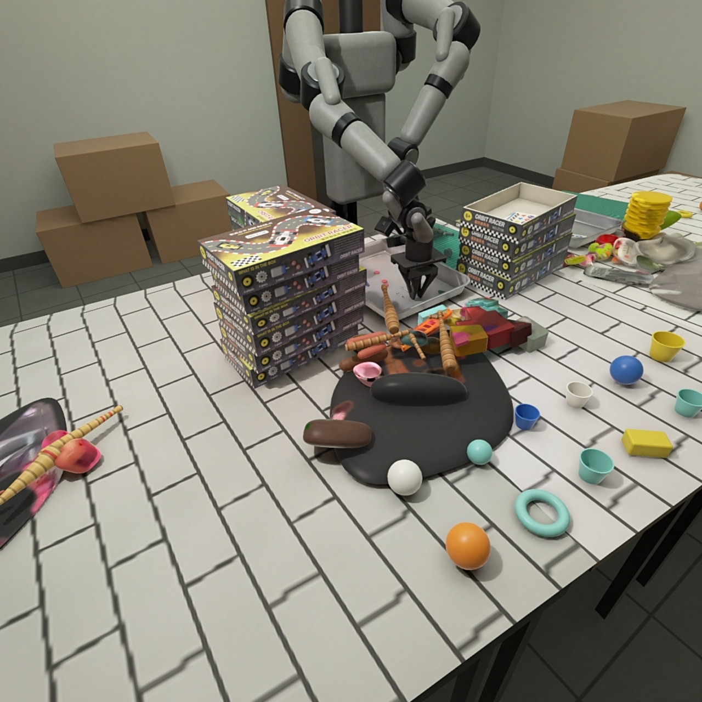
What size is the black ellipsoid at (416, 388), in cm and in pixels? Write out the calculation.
Physical size ≈ 15.2 cm
Opposite edges: (370, 388), (466, 388)
Apparent size = 466 - 370 = 96 px
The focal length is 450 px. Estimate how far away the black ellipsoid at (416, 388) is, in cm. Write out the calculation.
Distance = focal length · physical size / apparent size = 450 · 15.2 / 96 = 71.2 cm
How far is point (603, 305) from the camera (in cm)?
95.1
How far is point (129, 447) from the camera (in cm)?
68.5
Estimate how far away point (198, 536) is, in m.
0.56
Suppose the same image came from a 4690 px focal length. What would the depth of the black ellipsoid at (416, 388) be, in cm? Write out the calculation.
Distance = focal length · physical size / apparent size = 4690 · 15.2 / 96 = 742.6 cm
